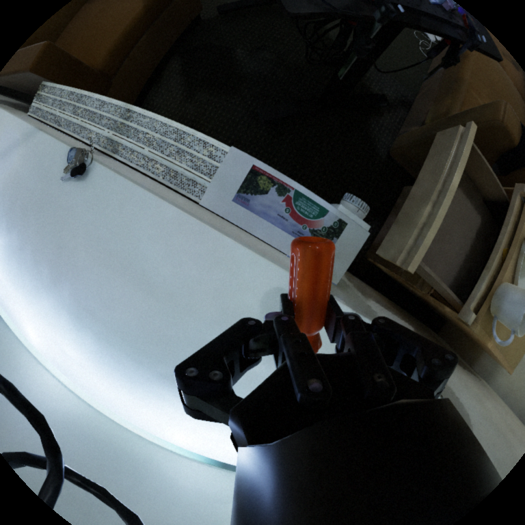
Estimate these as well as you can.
| the white cup at [510, 301] left/right of gripper | Right. |
| Vertical direction from the tool axis to the white cup at [510, 301] in wrist view | Down. |
| remaining fingertip advance to the white cup at [510, 301] | 64 mm. |
